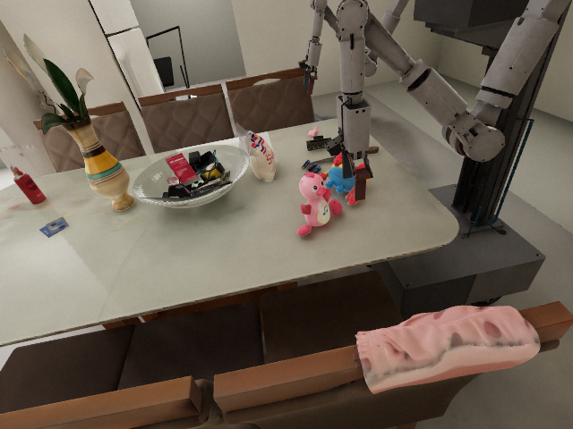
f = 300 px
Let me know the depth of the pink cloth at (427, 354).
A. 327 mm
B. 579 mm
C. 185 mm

A

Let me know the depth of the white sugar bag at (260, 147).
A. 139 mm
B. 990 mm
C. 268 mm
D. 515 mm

B

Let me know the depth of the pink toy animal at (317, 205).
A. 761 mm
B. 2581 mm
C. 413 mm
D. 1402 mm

A

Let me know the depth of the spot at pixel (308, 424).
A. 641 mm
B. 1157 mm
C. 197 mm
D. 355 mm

A

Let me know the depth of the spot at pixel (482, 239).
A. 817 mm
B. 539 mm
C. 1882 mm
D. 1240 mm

D

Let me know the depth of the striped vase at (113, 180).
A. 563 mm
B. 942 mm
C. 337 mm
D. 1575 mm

B

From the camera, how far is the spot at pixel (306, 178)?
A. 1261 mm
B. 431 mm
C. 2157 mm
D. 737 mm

D

